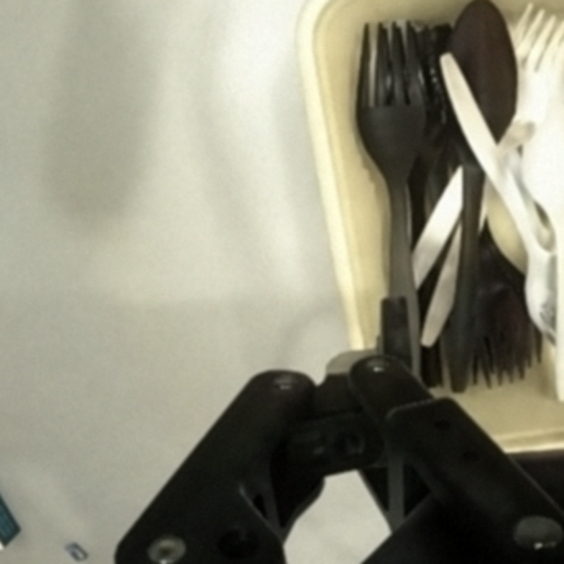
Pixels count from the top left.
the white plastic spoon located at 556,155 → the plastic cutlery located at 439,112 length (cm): 5.6
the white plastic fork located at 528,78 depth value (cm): 23.7
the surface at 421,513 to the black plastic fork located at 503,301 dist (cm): 19.9
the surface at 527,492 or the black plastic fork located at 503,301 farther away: black plastic fork located at 503,301
